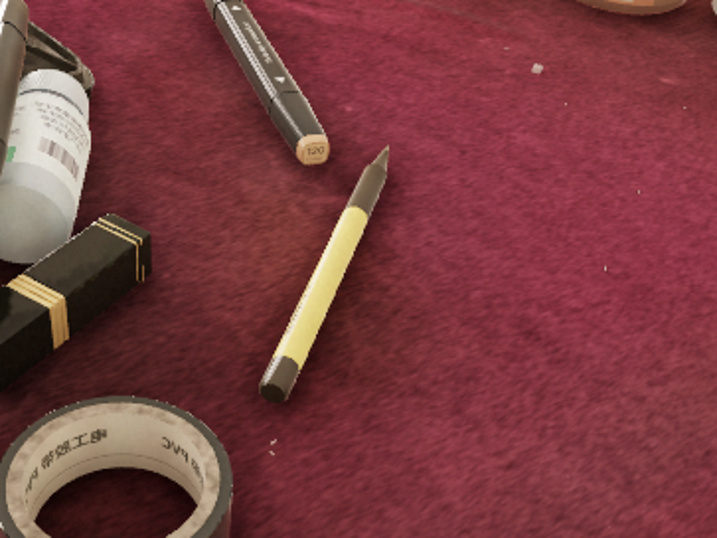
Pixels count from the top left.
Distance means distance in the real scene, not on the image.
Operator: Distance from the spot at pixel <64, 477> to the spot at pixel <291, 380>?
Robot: It's about 7.0 centimetres.
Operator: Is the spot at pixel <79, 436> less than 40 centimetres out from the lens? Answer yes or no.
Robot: Yes
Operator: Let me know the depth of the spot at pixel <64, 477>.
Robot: 27.1 centimetres or so.
